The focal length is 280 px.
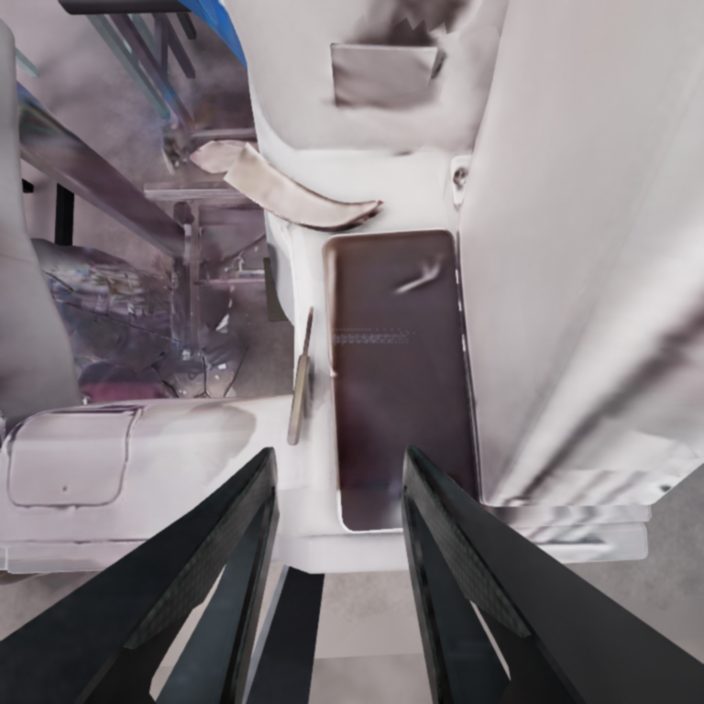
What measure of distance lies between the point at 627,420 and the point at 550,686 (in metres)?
0.106

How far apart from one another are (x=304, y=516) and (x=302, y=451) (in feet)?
0.115

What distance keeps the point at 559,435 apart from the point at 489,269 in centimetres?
7.2

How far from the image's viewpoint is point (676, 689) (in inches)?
1.12

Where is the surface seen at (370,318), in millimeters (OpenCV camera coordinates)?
(10, -18, 153)

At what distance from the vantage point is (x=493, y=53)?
117 millimetres

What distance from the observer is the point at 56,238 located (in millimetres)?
800

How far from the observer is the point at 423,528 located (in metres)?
0.080

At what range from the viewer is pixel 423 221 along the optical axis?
168 millimetres

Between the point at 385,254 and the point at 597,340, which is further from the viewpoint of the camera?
the point at 385,254

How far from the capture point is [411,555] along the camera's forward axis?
0.078 meters

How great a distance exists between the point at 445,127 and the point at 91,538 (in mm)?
311

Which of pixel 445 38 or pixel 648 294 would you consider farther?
pixel 445 38

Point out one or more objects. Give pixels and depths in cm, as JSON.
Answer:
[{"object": "dark smartphone", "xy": [399, 301], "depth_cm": 15.4}, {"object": "beige curved strip", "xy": [291, 197], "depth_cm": 16.2}, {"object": "thin screwdriver", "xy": [299, 392], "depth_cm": 15.2}]

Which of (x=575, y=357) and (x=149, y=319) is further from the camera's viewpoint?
(x=149, y=319)

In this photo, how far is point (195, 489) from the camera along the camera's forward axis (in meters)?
0.167

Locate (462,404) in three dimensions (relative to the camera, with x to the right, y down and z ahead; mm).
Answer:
(60, 28, 150)

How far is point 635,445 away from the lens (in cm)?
11.1
